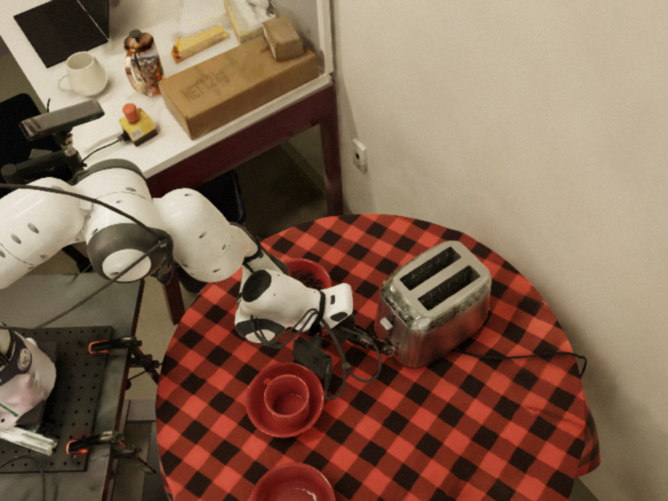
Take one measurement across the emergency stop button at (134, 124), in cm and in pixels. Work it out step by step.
Real size ≈ 10.6 cm
Opposite edges: (118, 120), (156, 131)
Size in pixels = √((156 - 118)² + (131 - 120)²) = 40 px
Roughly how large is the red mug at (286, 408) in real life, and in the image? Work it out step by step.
Real size ≈ 10.9 cm
Opposite edges: (285, 374), (288, 427)
Size in pixels = √((288 - 285)² + (427 - 374)²) = 53 px
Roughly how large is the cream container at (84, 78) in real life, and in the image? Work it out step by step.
Real size ≈ 12.8 cm
Opposite edges: (80, 94), (85, 51)
Size in pixels = √((85 - 80)² + (94 - 51)²) = 43 px
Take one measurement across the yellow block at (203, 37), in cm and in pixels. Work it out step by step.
Real size ≈ 19.0 cm
Opposite edges: (171, 54), (222, 28)
Size in pixels = √((222 - 171)² + (54 - 28)²) = 57 px
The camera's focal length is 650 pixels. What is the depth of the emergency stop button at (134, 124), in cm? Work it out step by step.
Distance = focal length · real size / size in pixels = 650 · 10.6 / 40 = 172.2 cm
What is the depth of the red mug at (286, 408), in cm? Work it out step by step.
Distance = focal length · real size / size in pixels = 650 · 10.9 / 53 = 133.7 cm
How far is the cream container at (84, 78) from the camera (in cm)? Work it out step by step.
Distance = focal length · real size / size in pixels = 650 · 12.8 / 43 = 193.5 cm
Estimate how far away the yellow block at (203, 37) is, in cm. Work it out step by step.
Distance = focal length · real size / size in pixels = 650 · 19.0 / 57 = 216.7 cm
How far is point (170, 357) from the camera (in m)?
1.472
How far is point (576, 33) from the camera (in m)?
1.118
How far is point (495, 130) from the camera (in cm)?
145.7
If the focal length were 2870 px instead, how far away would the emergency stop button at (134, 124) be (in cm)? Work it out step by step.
Distance = focal length · real size / size in pixels = 2870 · 10.6 / 40 = 760.5 cm
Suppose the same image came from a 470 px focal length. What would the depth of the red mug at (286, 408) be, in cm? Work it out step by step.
Distance = focal length · real size / size in pixels = 470 · 10.9 / 53 = 96.7 cm
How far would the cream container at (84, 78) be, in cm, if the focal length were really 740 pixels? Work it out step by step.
Distance = focal length · real size / size in pixels = 740 · 12.8 / 43 = 220.3 cm
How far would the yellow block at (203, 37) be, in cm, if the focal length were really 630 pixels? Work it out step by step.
Distance = focal length · real size / size in pixels = 630 · 19.0 / 57 = 210.0 cm
